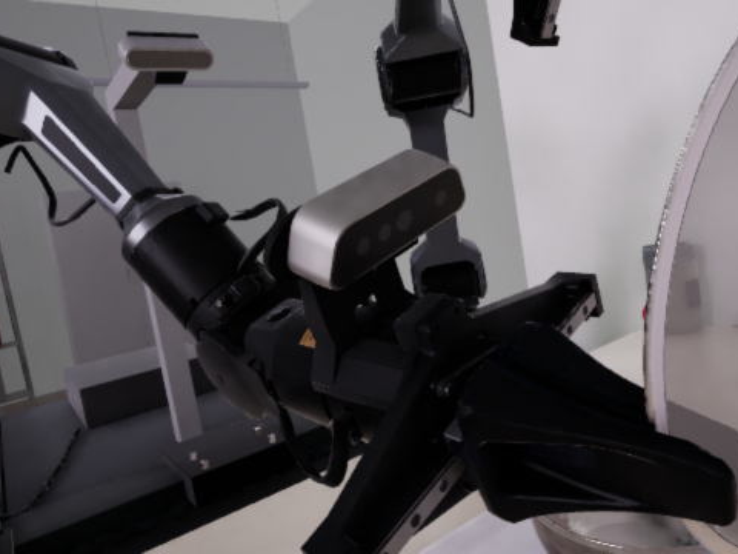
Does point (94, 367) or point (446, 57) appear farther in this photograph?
point (94, 367)

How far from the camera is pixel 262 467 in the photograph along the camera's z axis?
0.630 metres

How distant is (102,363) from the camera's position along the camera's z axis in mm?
1100

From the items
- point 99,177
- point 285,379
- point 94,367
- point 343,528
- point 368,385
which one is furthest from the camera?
point 94,367

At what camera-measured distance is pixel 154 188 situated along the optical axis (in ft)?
1.070

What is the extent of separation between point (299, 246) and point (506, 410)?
0.085m

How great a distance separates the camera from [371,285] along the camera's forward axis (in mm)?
227

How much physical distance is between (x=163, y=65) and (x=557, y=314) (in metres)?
0.488

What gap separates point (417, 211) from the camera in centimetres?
20.3

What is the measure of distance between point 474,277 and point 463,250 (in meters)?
0.040

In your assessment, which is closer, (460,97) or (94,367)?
(460,97)

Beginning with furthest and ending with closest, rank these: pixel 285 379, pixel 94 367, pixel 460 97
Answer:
pixel 94 367, pixel 460 97, pixel 285 379

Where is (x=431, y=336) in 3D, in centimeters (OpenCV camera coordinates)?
(2.2, 2.0, 19.1)

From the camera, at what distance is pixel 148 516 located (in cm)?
59.0

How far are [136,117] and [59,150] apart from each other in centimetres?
46.5

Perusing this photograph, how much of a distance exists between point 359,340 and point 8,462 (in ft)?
2.714

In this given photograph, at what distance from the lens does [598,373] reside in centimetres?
17.7

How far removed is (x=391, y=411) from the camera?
18.6 cm

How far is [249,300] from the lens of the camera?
309 mm

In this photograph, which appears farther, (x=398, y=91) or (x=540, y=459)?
(x=398, y=91)

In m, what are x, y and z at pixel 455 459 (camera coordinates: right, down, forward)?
(0.029, 0.061, 0.185)

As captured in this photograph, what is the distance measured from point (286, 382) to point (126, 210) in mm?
148

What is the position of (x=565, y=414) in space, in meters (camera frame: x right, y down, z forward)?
(0.059, 0.041, 0.165)
